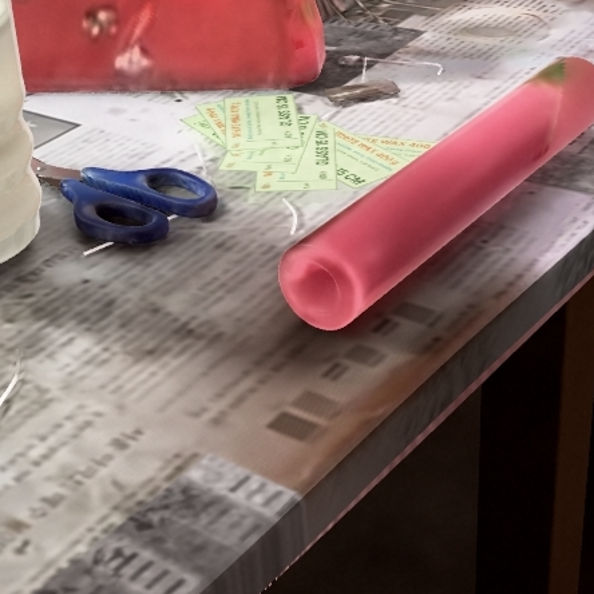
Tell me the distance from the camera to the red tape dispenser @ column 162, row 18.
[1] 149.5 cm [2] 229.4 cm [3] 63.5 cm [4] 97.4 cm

[3]

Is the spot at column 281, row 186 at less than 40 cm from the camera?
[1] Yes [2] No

[2]

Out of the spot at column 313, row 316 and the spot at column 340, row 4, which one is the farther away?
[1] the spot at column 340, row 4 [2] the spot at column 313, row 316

[1]

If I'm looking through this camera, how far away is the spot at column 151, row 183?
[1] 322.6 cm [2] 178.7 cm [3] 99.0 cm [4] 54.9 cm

[4]

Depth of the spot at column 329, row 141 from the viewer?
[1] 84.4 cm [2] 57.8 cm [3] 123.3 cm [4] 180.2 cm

[2]

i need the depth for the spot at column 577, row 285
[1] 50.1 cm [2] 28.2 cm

[1]

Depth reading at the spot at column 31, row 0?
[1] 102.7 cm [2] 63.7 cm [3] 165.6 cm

[2]

